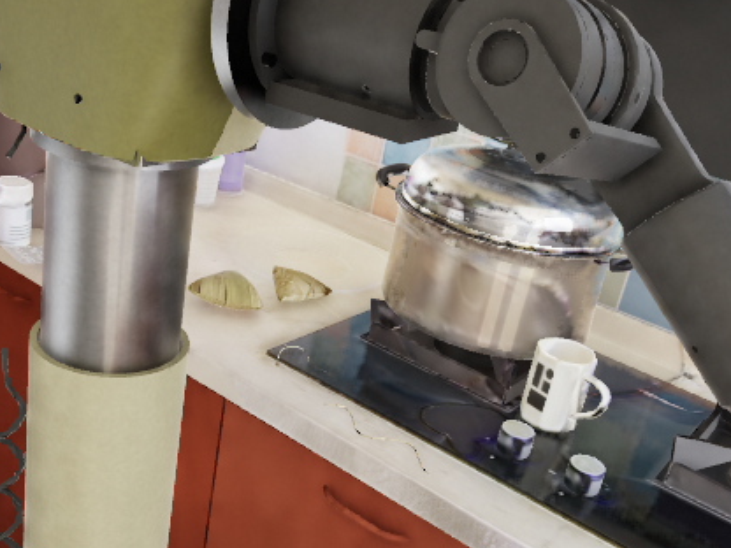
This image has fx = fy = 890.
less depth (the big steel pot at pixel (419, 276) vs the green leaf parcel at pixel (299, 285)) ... the big steel pot
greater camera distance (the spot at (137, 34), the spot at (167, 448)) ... the spot at (167, 448)
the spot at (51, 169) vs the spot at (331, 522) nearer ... the spot at (51, 169)
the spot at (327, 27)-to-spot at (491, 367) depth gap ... 27.2 inches
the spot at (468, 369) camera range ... 47.2 inches
